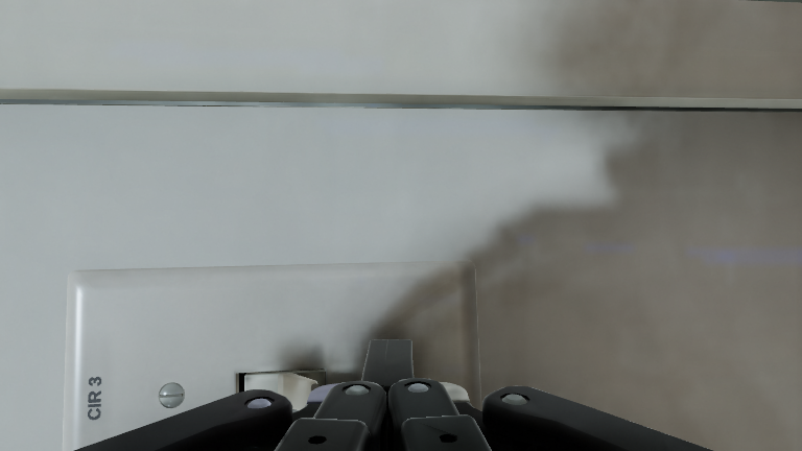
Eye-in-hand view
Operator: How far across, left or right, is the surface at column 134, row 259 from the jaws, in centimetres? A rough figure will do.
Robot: 7 centimetres to the left.
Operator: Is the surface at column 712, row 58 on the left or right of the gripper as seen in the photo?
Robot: Right.
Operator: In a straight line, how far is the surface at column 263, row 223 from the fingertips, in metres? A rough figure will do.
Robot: 0.06 metres.
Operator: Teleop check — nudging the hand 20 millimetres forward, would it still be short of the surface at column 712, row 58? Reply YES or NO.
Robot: YES.
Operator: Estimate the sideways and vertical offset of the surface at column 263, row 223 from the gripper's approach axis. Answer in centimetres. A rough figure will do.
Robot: 4 centimetres to the left, 4 centimetres up.
